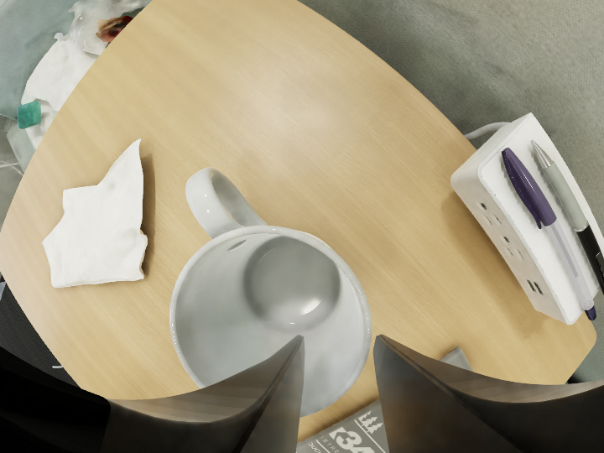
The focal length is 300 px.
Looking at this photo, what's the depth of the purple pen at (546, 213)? 14.7 centimeters
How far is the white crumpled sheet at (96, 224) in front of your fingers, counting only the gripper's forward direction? 12.5 centimeters
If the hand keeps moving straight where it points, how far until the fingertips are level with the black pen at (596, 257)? 4.8 centimeters
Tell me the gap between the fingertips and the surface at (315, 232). 13.6 centimeters
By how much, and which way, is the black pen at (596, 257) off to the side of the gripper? Right: 18.2 centimeters
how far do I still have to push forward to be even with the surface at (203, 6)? 25.5 centimeters
